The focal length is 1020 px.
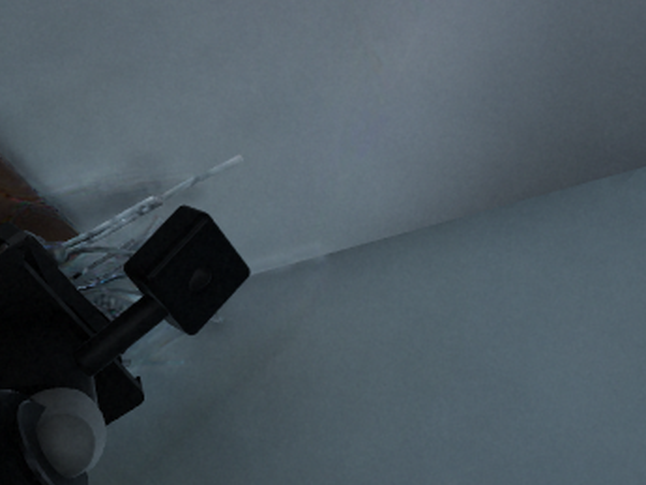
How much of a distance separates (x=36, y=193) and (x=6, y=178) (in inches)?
0.99

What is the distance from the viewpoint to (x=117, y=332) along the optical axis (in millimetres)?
432

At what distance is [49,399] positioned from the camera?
1.253 ft

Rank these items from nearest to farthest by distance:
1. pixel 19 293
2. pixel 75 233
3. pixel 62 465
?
1. pixel 62 465
2. pixel 19 293
3. pixel 75 233

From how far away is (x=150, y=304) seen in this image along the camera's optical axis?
1.425 ft

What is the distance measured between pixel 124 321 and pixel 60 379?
0.125ft

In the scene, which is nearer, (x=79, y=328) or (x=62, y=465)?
(x=62, y=465)

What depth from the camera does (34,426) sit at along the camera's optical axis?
0.350m

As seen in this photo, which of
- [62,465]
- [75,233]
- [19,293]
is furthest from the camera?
[75,233]

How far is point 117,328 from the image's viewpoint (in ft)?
1.419

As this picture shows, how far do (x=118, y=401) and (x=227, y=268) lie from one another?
8.9cm

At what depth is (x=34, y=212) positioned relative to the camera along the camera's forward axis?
70.2 cm

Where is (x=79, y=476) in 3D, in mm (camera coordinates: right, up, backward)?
(-89, -85, -362)

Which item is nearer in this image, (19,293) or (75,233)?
(19,293)

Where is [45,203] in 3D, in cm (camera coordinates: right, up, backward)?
(-19.4, 2.8, -69.7)

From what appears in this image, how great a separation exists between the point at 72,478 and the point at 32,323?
10.3 cm

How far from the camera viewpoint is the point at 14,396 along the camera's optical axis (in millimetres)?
359

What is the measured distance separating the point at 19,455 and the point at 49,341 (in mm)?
100

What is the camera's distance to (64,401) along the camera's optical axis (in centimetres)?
37.7

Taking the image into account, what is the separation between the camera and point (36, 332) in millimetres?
432

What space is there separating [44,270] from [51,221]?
0.902ft

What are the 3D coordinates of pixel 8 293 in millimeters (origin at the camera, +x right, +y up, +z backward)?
(-136, -22, -429)
